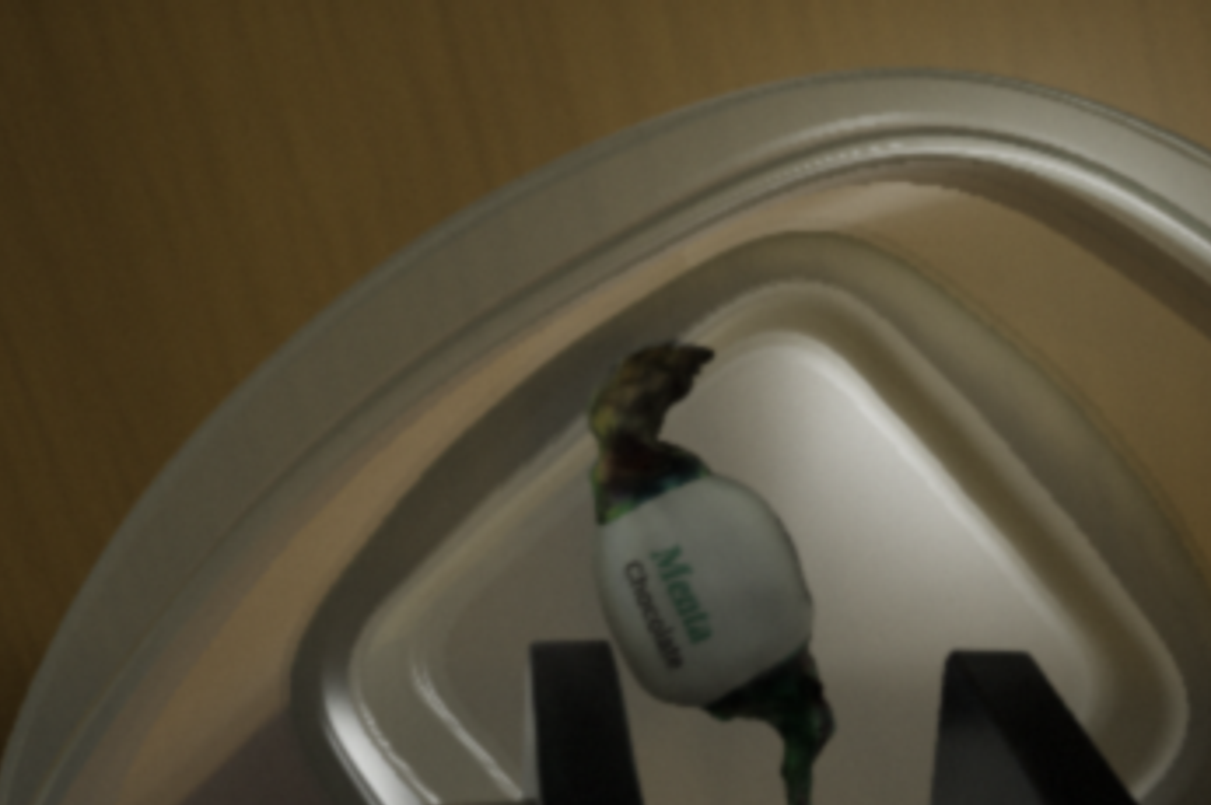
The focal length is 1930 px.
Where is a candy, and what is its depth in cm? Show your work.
Position in the image: (705, 624)
Edge pixels: (623, 654), (804, 578)
Apparent size = sqrt((804 - 623)**2 + (654 - 578)**2) = 196 px
True size ~ 2.0 cm
Distance = focal length * true size / apparent size = 1930 * 2.0 / 196 = 19.7 cm
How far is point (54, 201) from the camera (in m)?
0.202
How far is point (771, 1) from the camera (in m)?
0.194
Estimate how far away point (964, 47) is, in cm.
19.4
